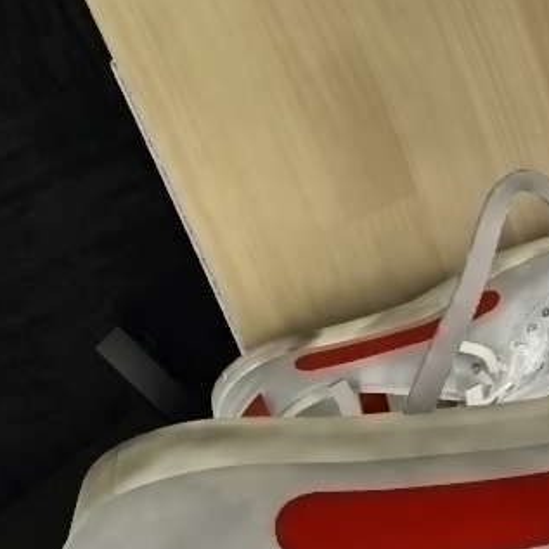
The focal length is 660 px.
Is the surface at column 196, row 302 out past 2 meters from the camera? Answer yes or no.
No
